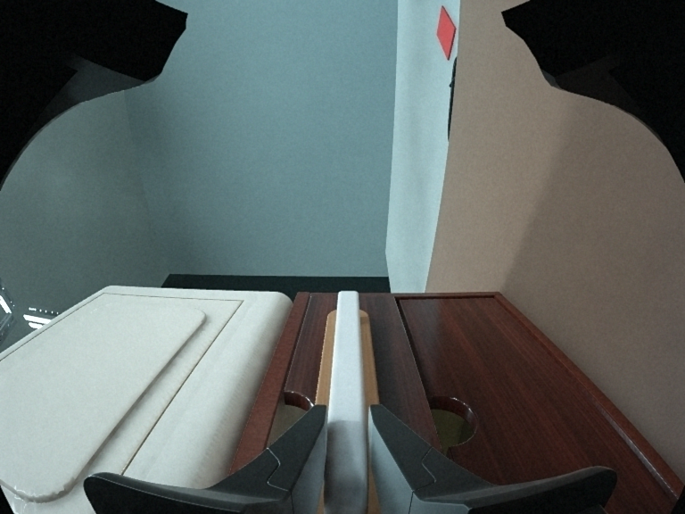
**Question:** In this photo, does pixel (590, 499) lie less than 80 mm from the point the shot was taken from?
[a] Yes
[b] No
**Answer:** a

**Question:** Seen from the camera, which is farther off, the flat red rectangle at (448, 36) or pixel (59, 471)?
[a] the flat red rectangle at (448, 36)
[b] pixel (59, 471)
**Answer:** a

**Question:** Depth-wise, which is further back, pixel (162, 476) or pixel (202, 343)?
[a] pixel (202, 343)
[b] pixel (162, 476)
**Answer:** a

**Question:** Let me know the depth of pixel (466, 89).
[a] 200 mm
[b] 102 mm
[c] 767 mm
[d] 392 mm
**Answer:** d

